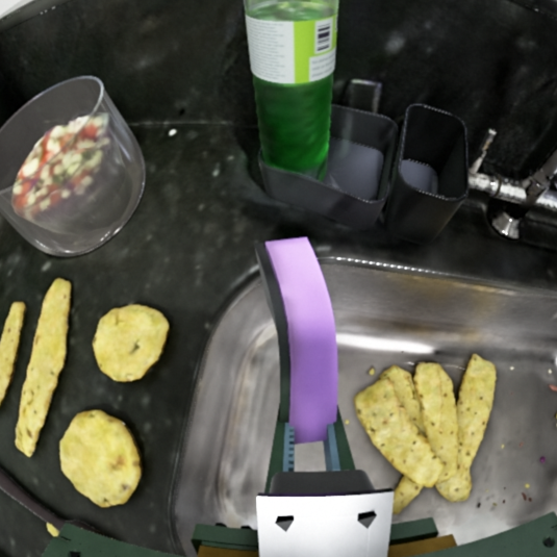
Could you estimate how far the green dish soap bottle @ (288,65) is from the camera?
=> 0.169m
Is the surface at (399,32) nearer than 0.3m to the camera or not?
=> yes
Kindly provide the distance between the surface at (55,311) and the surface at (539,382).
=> 0.610m
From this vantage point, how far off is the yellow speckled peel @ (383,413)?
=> 0.356m
